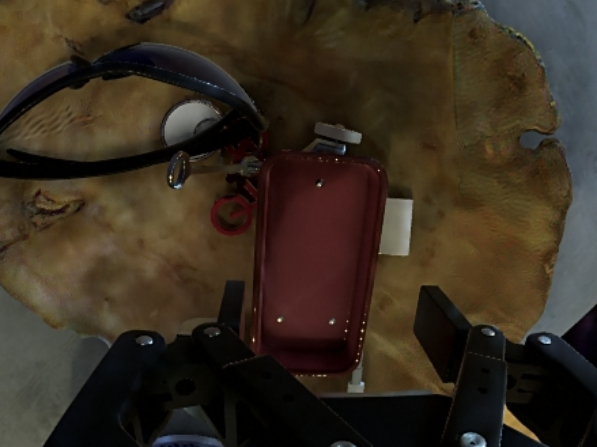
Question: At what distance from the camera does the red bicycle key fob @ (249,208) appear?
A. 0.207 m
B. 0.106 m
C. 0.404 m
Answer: A

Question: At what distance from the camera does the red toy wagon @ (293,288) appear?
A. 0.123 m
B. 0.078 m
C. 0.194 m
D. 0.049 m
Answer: C

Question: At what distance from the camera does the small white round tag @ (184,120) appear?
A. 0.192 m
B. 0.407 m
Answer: A

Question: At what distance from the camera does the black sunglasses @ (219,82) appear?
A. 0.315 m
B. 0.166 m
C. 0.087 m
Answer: B

